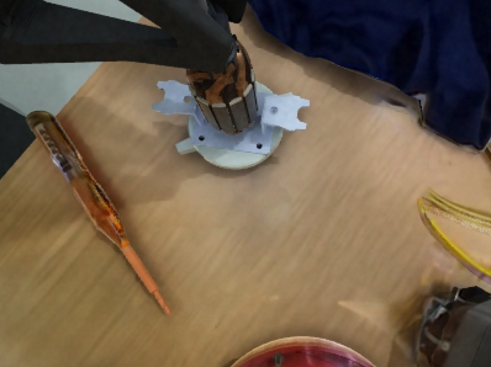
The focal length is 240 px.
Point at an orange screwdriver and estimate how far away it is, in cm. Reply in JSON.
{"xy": [72, 158], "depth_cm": 13.5}
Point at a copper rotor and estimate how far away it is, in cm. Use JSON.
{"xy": [223, 101], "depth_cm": 10.1}
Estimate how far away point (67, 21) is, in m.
0.075
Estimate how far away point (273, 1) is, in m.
0.143
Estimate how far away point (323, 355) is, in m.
0.124
